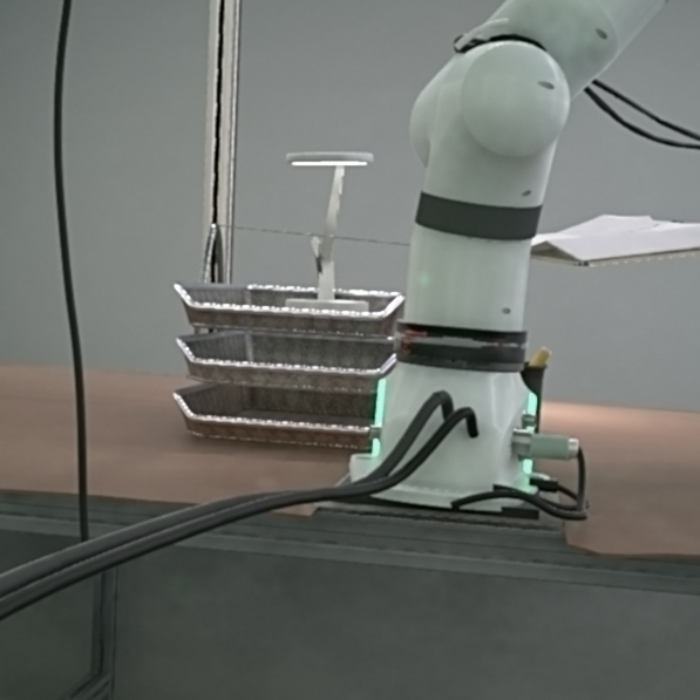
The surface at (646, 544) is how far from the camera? Looks like 83.1cm.
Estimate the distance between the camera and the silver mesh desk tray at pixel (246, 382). Around 124.1cm.
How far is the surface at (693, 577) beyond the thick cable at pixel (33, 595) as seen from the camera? Something like 35.6cm.
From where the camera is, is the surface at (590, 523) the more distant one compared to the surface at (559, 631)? no
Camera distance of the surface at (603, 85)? The surface at (603, 85) sits about 103.6cm away.
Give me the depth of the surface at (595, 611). The camera is 201.1cm from the surface at (595, 611).
